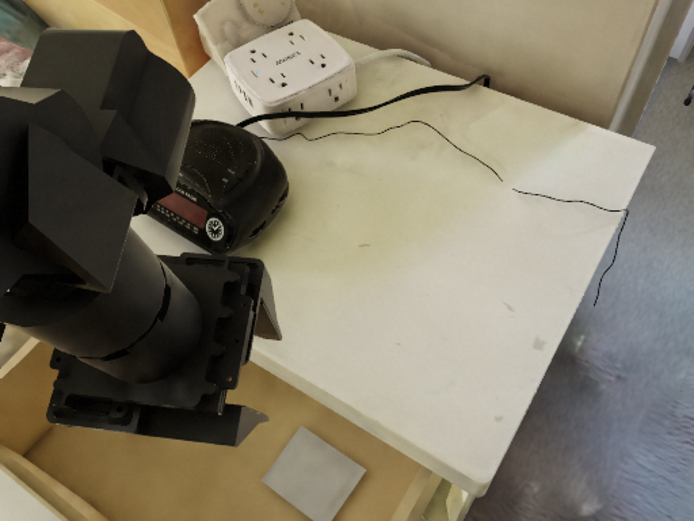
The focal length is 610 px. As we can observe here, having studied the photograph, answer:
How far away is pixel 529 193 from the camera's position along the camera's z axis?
0.54 meters

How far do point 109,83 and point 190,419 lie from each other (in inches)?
7.01

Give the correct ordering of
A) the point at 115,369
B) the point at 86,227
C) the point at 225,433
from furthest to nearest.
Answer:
1. the point at 225,433
2. the point at 115,369
3. the point at 86,227

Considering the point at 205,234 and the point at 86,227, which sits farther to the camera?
the point at 205,234

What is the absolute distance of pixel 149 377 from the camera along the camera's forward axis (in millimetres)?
300

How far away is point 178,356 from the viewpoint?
0.980 feet

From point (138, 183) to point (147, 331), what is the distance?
0.06 m

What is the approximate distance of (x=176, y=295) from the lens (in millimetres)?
281

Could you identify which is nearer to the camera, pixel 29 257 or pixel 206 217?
pixel 29 257

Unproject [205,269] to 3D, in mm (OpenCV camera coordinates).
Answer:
(-76, 5, 330)

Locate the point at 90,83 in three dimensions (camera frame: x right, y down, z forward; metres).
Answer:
(-0.095, -0.065, 0.227)

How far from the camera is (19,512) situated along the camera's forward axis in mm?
461

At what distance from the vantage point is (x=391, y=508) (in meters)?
0.57

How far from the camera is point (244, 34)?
2.101 ft

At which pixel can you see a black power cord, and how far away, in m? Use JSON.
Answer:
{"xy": [399, 98], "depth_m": 0.567}

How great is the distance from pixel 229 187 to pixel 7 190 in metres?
0.35

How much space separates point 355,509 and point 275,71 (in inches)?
16.74

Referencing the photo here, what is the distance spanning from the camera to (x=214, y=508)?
587mm
